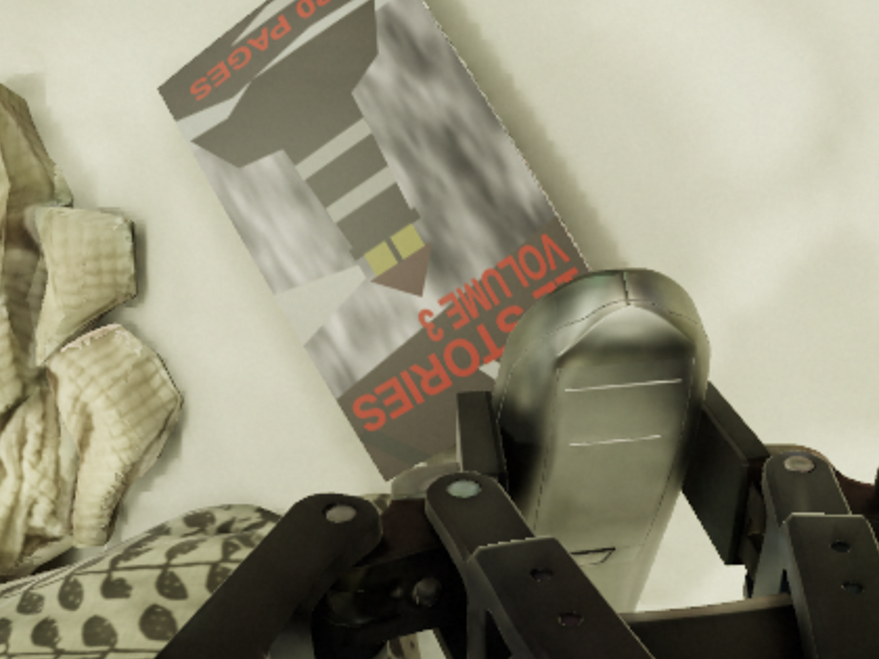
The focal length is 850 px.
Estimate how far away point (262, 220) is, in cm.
30.1
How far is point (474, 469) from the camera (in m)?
0.134
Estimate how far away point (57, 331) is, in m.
0.337
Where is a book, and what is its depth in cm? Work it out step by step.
Position in the image: (327, 208)
Edges: (261, 274), (506, 127)
Span in pixels = √((506 − 261)² + (274 − 127)²) = 286 px
Actual span ≈ 10.2 cm
Distance from the camera = focal length × actual span ÷ span in pixels = 850 × 10.2 ÷ 286 = 30.3 cm
